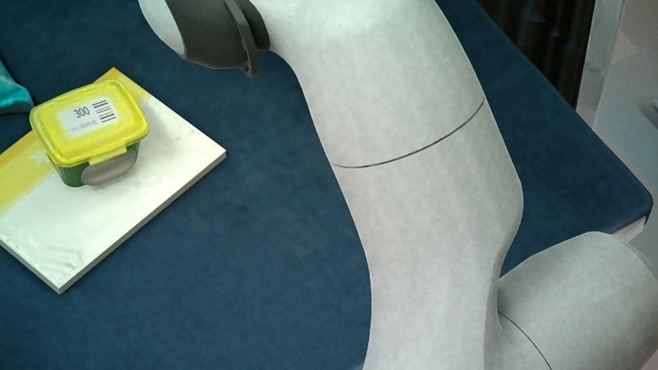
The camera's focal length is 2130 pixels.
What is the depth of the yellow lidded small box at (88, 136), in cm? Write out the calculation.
Real span ≈ 9.5 cm
Opposite edges: (48, 156), (141, 110)
Span in the image = √((141 - 48)² + (156 - 110)²) = 104 px
Distance = focal length · real span / span in the image = 2130 · 9.5 / 104 = 194.6 cm
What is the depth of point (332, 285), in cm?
190.1
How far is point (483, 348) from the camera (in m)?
1.374
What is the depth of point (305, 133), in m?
2.001
